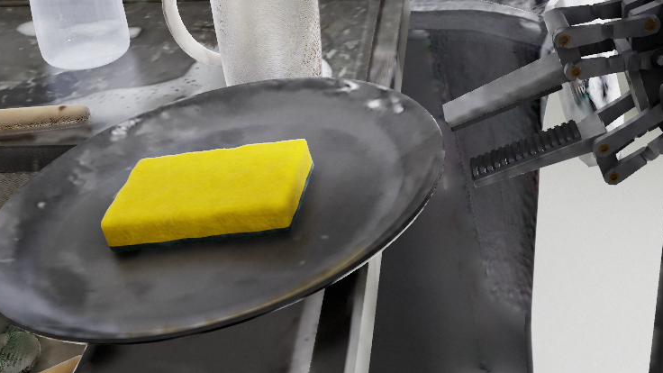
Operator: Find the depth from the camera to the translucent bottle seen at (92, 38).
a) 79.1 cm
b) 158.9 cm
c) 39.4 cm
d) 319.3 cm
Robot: a)
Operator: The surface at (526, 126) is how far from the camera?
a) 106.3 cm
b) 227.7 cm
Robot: a)
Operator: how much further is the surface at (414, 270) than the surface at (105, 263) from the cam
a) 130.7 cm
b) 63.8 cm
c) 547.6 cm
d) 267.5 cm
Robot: b)
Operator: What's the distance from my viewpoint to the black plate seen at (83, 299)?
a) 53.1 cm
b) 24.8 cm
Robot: a)
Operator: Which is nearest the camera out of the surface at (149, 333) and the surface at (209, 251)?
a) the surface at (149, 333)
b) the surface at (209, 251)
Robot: a)
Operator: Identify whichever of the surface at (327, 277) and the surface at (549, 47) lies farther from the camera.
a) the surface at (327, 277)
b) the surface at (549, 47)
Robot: b)
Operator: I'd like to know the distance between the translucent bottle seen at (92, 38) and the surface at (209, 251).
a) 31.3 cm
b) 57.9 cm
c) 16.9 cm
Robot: a)
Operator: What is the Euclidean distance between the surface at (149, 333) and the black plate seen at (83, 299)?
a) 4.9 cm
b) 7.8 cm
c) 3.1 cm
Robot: b)
